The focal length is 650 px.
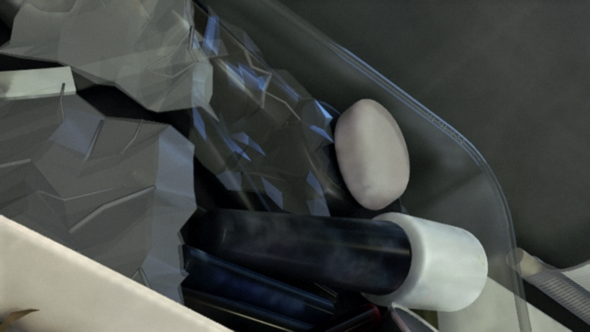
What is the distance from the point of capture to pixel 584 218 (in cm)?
33.0

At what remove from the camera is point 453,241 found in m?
0.223

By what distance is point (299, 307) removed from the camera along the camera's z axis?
0.630 ft

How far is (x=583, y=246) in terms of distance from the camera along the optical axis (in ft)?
1.135

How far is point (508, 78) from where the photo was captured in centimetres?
27.4

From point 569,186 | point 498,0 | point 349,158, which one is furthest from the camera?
point 569,186

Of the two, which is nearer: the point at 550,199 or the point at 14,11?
the point at 14,11

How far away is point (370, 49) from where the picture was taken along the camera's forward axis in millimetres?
271

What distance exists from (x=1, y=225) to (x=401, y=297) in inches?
5.54

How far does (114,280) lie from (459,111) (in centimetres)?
21.3

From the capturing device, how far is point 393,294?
21.4cm

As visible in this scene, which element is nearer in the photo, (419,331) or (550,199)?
(419,331)

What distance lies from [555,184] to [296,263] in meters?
0.180

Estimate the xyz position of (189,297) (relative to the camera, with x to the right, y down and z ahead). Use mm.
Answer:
(-27, 34, 168)

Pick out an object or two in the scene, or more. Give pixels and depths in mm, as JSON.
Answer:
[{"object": "tube", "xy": [392, 262], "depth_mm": 205}, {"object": "clear wrapper", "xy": [288, 133], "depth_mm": 211}, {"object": "dark blue rod", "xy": [262, 287], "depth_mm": 182}]

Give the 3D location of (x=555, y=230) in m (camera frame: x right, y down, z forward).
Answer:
(0.135, 0.033, 0.339)

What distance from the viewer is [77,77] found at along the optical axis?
17.9cm

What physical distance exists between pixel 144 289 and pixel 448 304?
144mm
